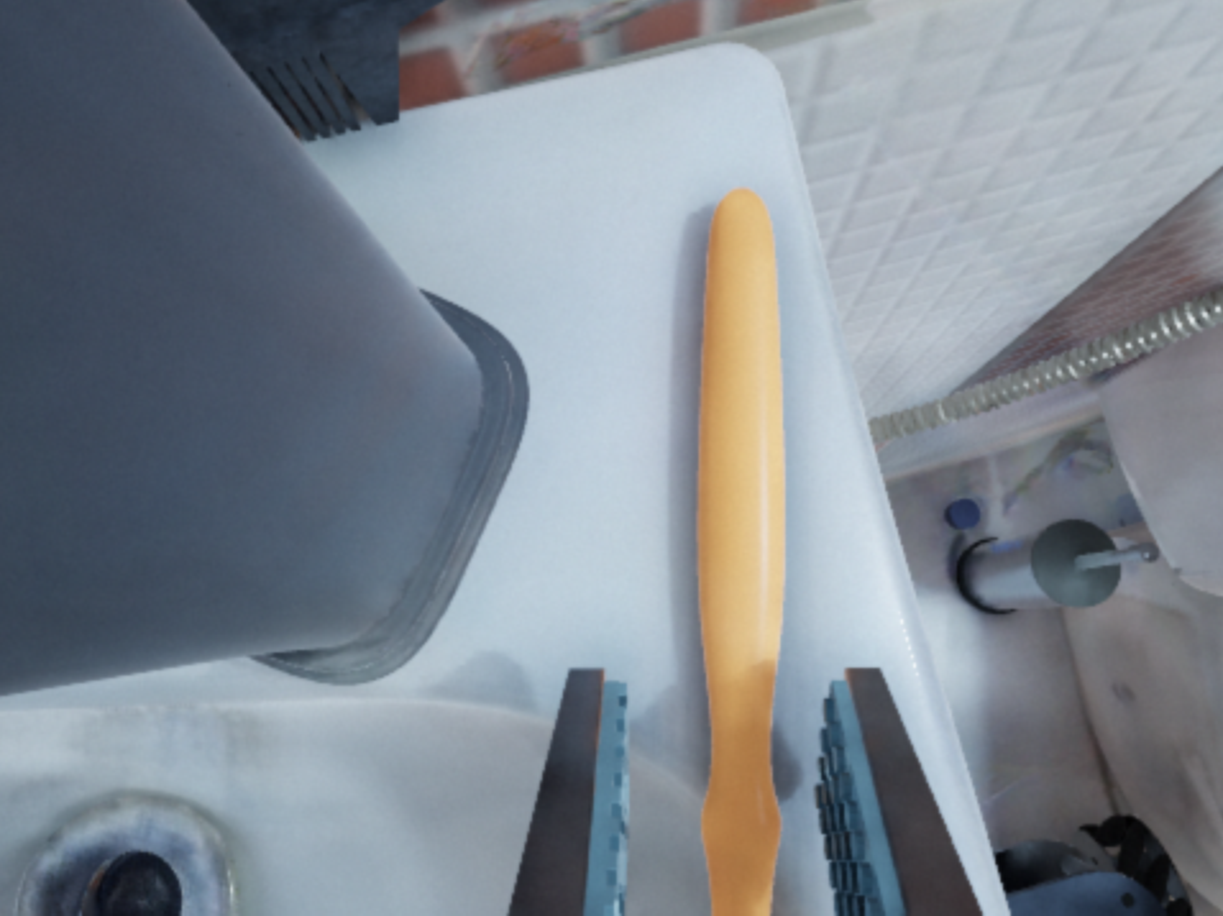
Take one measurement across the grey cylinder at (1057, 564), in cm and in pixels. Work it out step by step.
Real span ~ 8.6 cm
Edge pixels: (1054, 522), (1060, 606)
Span in pixels = sqrt((1060 - 1054)**2 + (606 - 522)**2) = 84 px
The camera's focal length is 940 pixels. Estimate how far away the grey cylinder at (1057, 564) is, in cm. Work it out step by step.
Depth = focal length * real span / span in pixels = 940 * 8.6 / 84 = 96.2 cm
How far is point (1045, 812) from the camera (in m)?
1.169
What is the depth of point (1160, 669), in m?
0.963
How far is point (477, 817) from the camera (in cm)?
21.7
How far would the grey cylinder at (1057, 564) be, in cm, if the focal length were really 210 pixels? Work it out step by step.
Depth = focal length * real span / span in pixels = 210 * 8.6 / 84 = 21.5 cm
